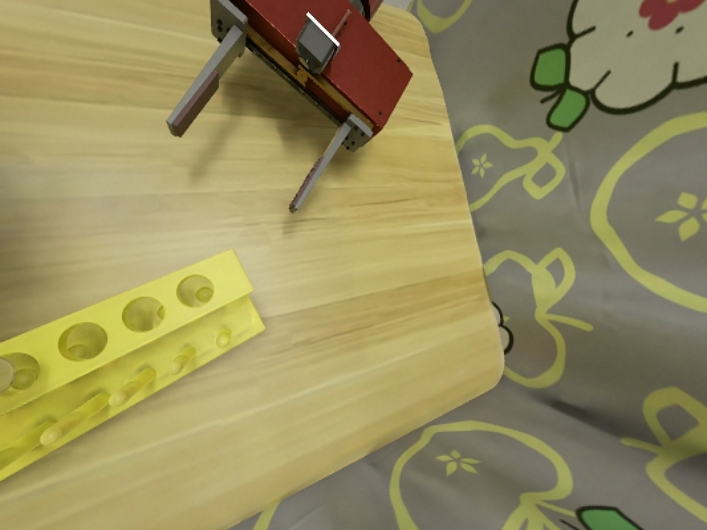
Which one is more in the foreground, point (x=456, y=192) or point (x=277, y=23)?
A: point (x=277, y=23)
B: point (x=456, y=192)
A

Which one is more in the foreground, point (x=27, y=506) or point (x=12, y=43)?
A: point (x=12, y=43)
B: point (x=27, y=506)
B

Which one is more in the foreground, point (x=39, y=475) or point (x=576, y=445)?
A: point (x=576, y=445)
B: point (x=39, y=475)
B

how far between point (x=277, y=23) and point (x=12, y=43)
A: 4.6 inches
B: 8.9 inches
B

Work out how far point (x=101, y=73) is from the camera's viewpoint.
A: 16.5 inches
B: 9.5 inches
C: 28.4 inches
B

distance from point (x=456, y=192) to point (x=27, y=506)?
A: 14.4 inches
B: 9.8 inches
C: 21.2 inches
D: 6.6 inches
C

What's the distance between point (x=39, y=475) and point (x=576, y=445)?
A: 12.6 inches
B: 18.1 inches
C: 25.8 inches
B

